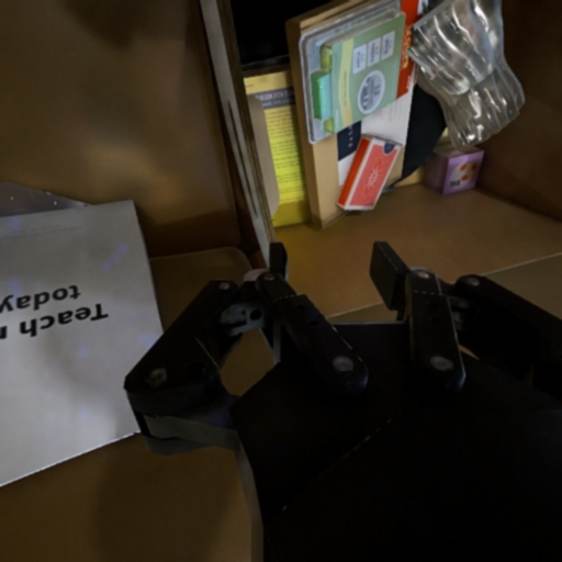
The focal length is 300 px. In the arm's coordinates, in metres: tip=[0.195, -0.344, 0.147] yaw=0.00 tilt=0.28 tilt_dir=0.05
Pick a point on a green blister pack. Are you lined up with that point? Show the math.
Green blister pack: pixel (335, 59)
Where the gripper would land: (267, 200)
Offset right in the image ~ 0.071 m
Offset up in the image ~ 0.113 m
Image right, in the arm's axes = (cos(yaw), sin(yaw)) = (cos(0.00), sin(0.00)) = (1.000, 0.000)
Image up, in the arm's axes = (-sin(yaw), cos(yaw)) = (0.000, 1.000)
Move = offset right * image right + offset up * image up = 0.071 * (1.000, 0.000) + 0.113 * (0.000, 1.000) = (0.071, 0.113) m
Target = tip + move = (0.195, -0.344) + (0.071, 0.113) = (0.266, -0.231) m
Distance to move = sqrt(0.071**2 + 0.113**2) = 0.133 m
Lined up (within 0.02 m)? 0.133 >= 0.02, so no
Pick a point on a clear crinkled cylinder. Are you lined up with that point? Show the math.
Clear crinkled cylinder: pixel (441, 36)
Where the gripper would land: (267, 200)
Offset right in the image ~ 0.212 m
Offset up in the image ~ 0.141 m
Image right, in the arm's axes = (cos(yaw), sin(yaw)) = (cos(0.00), sin(0.00)) = (1.000, 0.000)
Image up, in the arm's axes = (-sin(yaw), cos(yaw)) = (0.000, 1.000)
Move = offset right * image right + offset up * image up = 0.212 * (1.000, 0.000) + 0.141 * (0.000, 1.000) = (0.212, 0.141) m
Target = tip + move = (0.195, -0.344) + (0.212, 0.141) = (0.407, -0.203) m
Distance to move = sqrt(0.212**2 + 0.141**2) = 0.255 m
Lined up (within 0.02 m)? 0.255 >= 0.02, so no
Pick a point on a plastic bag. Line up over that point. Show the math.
Plastic bag: pixel (15, 203)
Where the gripper would land: (267, 200)
Offset right in the image ~ -0.274 m
Offset up in the image ~ -0.020 m
Image right, in the arm's axes = (cos(yaw), sin(yaw)) = (cos(0.00), sin(0.00)) = (1.000, 0.000)
Image up, in the arm's axes = (-sin(yaw), cos(yaw)) = (0.000, 1.000)
Move = offset right * image right + offset up * image up = -0.274 * (1.000, 0.000) + (-0.020) * (0.000, 1.000) = (-0.274, -0.020) m
Target = tip + move = (0.195, -0.344) + (-0.274, -0.020) = (-0.079, -0.364) m
Distance to move = sqrt((-0.274)**2 + (-0.020)**2) = 0.275 m
Lined up before the move (within 0.02 m)? 0.275 >= 0.02, so no
